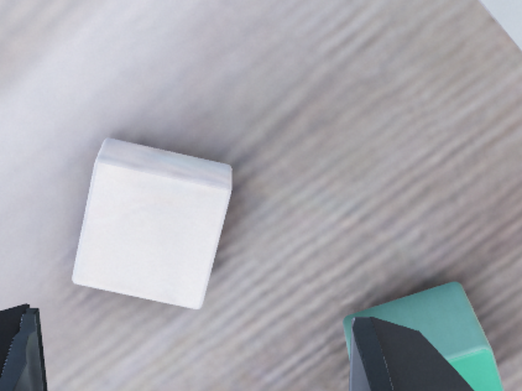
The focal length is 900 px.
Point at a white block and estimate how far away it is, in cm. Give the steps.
Position in the image: (154, 232)
Edges: (137, 296), (168, 151)
Apparent size = √((168 − 137)² + (296 − 151)²) = 148 px
Physical size ≈ 3.3 cm
Distance from the camera = focal length × physical size / apparent size = 900 × 3.3 / 148 = 20.1 cm
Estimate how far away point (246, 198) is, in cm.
20.5
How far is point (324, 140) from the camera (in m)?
0.200
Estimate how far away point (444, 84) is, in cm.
19.6
